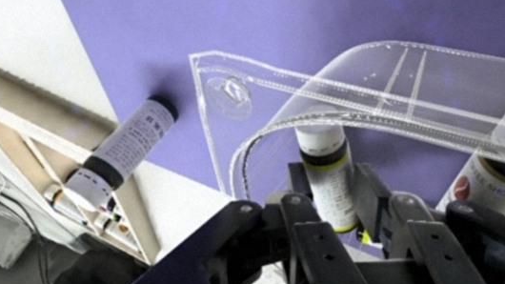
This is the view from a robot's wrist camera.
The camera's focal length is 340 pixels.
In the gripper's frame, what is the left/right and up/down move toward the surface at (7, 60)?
0.246 m to the left, then 0.046 m up

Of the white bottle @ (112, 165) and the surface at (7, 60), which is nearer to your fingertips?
The white bottle @ (112, 165)

